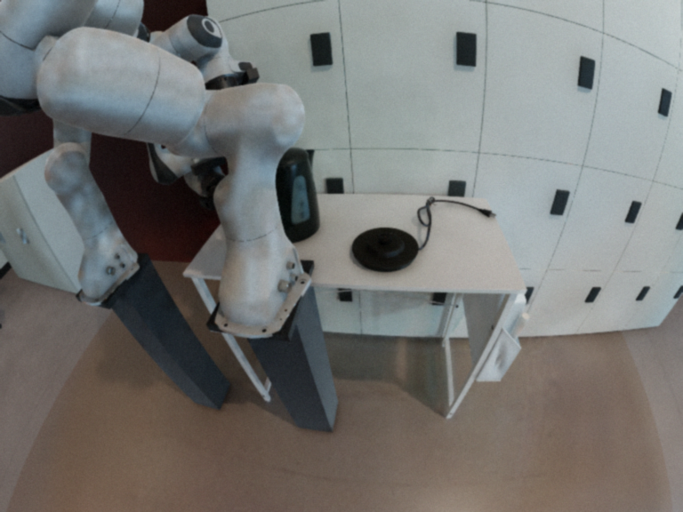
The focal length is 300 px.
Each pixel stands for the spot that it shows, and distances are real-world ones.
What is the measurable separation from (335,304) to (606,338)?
1493 mm

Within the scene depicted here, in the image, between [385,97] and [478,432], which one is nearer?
[385,97]

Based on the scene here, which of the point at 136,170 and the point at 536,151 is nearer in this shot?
the point at 536,151

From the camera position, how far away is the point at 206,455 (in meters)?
0.95

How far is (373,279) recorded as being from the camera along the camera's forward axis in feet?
2.02

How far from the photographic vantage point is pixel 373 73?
0.69 metres

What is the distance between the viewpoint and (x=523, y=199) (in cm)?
83.7

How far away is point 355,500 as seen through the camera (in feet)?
2.67

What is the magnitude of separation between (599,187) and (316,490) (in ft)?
4.76

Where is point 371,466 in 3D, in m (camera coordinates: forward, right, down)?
(0.916, 0.109, 0.772)

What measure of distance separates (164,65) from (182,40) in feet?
1.04

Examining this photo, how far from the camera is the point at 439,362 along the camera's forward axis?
4.081 ft

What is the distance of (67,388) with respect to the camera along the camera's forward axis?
1.12m

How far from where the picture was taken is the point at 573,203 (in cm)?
80.0

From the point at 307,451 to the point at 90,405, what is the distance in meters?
1.21

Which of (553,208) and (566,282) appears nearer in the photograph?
(553,208)

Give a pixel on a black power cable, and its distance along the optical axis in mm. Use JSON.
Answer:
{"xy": [486, 212], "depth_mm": 766}

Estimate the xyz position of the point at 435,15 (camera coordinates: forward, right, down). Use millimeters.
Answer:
(560, 235, -603)
